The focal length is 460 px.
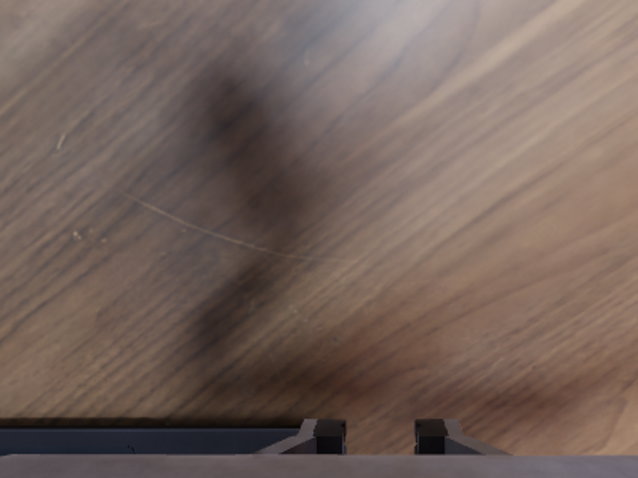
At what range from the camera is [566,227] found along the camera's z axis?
174 mm

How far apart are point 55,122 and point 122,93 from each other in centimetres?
2.8

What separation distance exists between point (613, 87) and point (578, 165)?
0.101 feet

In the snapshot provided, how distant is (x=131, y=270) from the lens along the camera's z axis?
7.83 inches

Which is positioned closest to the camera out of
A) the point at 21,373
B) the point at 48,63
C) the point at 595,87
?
the point at 595,87

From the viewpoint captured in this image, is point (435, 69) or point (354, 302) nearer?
point (435, 69)

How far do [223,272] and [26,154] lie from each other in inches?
3.34

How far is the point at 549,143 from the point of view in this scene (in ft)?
0.549

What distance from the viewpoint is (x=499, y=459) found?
10.4 centimetres

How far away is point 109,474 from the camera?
0.355 feet

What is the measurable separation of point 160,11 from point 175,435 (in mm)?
167

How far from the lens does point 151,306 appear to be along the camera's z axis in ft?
0.662

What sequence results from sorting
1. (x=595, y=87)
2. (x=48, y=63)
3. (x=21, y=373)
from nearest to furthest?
(x=595, y=87) < (x=48, y=63) < (x=21, y=373)

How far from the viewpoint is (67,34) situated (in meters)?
0.178

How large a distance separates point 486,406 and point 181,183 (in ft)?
0.524

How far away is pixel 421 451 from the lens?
142 mm

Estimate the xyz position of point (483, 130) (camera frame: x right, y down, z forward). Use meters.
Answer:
(0.063, -0.041, 0.169)

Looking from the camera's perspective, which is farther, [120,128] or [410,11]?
[120,128]

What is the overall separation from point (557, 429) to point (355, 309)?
0.354 feet

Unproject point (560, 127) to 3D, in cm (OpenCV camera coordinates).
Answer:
(9.2, -4.3, 16.5)

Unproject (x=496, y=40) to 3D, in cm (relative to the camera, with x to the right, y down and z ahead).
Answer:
(6.5, -7.2, 16.1)

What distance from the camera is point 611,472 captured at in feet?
0.311

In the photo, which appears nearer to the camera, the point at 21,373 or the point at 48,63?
the point at 48,63
